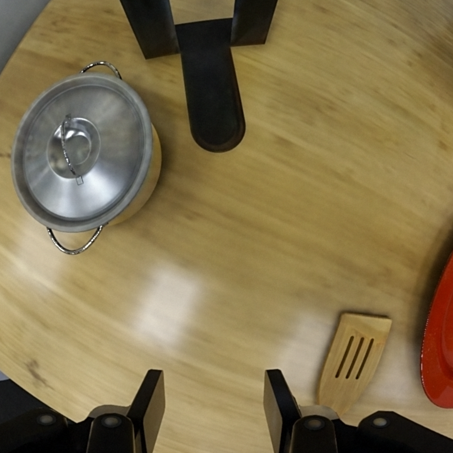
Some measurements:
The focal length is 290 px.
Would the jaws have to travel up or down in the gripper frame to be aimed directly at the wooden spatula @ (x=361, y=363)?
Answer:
down
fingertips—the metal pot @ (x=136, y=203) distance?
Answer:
about 14.5 centimeters
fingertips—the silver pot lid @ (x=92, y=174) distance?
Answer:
about 15.3 centimeters
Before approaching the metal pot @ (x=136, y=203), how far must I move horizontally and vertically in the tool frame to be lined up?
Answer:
6.0 centimeters to the left, then 8.8 centimeters up
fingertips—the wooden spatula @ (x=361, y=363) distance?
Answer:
about 19.6 centimeters
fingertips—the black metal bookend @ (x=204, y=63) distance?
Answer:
about 25.3 centimeters
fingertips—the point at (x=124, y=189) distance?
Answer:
about 13.7 centimeters
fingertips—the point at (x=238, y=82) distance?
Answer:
about 23.7 centimeters
